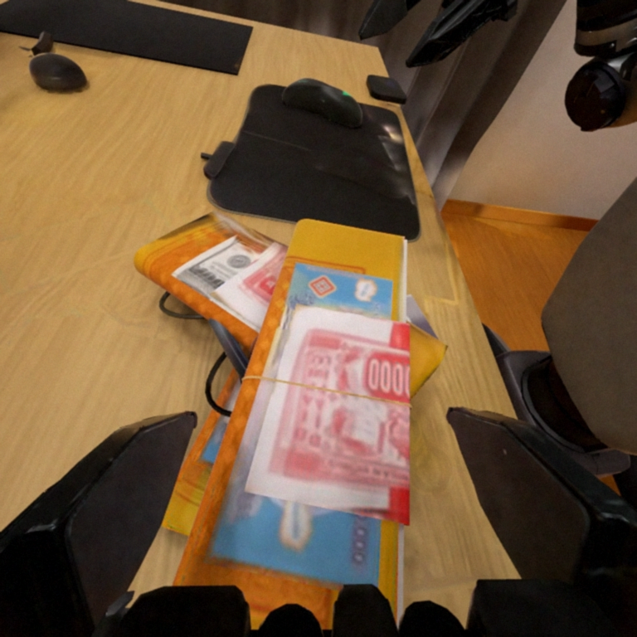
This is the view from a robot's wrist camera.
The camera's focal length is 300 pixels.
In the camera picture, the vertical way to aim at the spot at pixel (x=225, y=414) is down.
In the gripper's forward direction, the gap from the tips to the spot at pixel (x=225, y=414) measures six centimetres.
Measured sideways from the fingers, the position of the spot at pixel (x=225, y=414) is five centimetres left.
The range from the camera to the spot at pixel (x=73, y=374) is twenty-one centimetres.
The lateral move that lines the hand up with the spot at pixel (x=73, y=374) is eighteen centimetres left.
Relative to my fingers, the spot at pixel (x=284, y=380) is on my left.
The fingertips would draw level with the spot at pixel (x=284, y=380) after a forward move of four centimetres.
